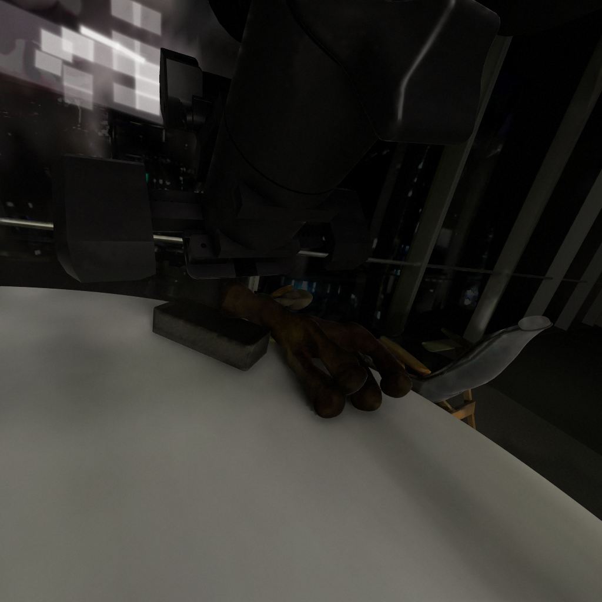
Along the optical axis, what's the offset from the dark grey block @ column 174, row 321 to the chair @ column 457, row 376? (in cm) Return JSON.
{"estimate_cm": 113.5}
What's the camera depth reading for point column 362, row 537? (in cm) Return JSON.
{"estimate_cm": 16.9}
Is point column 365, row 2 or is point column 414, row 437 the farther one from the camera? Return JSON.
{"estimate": "point column 414, row 437"}
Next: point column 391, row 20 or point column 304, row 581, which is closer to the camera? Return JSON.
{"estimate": "point column 391, row 20"}
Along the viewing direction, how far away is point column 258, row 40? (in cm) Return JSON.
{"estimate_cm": 7.9}
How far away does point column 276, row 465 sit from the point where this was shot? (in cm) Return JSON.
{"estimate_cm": 20.0}
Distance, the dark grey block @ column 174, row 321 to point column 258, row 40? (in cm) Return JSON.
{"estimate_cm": 27.5}
